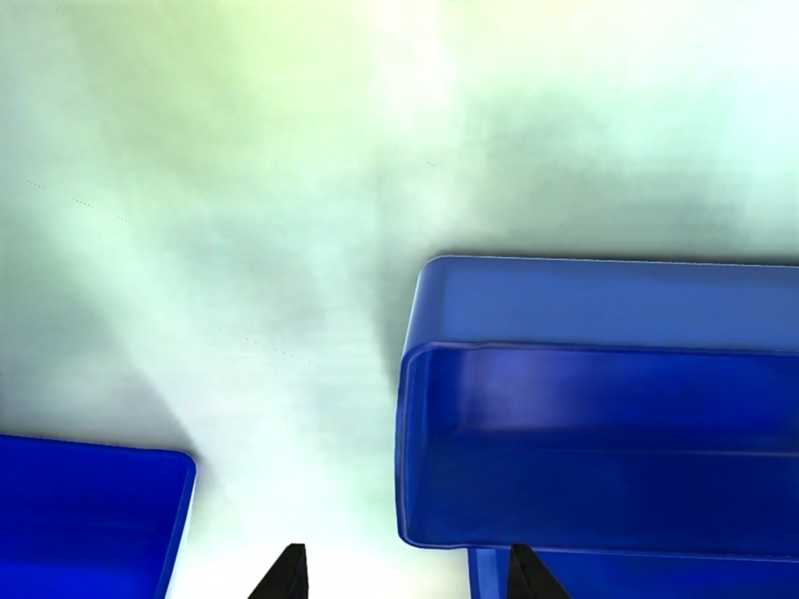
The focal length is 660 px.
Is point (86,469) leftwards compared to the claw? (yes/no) Yes.
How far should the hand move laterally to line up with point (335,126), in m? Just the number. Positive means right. -0.015
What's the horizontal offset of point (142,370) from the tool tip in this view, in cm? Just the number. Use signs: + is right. -7.3
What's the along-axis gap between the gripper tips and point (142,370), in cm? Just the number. 6.3
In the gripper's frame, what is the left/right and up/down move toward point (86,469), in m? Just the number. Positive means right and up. [-0.099, -0.034]
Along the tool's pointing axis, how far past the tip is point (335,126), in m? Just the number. 0.045
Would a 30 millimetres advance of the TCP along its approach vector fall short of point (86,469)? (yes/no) Yes.
